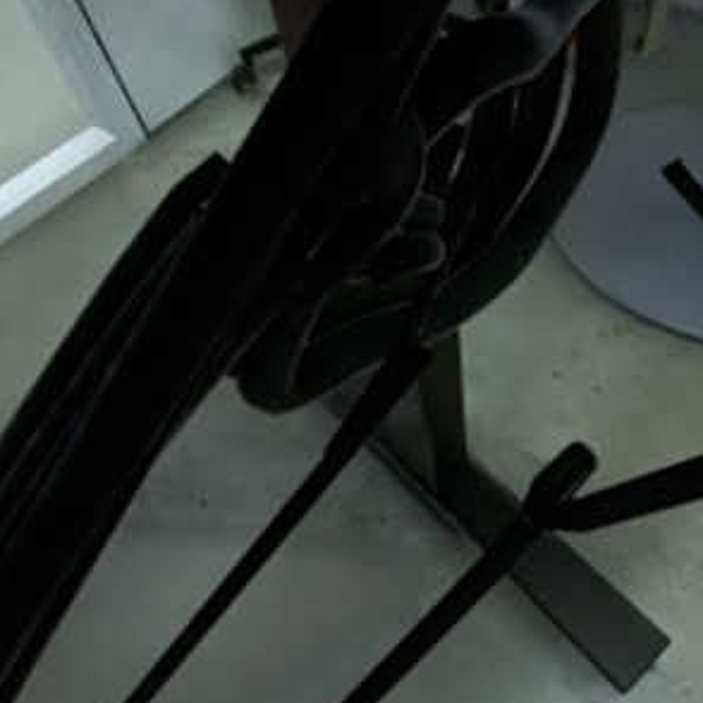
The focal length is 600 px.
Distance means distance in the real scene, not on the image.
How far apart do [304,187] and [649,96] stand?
138.6 cm

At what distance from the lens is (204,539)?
84.0 centimetres

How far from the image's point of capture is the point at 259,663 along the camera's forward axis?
2.413 ft

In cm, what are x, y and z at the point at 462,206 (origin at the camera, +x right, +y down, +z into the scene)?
(3.0, -4.0, 16.1)

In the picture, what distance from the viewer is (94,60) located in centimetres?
128.0

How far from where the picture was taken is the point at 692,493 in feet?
0.245

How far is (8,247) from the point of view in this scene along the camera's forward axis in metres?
1.310

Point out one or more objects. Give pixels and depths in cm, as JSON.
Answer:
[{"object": "cable", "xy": [591, 75], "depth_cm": 21.6}]

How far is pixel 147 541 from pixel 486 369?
1.812 feet

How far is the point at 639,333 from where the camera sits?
0.903 metres

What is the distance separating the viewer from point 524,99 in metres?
0.232

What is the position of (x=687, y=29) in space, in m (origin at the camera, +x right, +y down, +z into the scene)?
(0.770, -0.741, 1.337)

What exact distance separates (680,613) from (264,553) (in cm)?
71.3

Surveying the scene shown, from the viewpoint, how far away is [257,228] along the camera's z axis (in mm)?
97
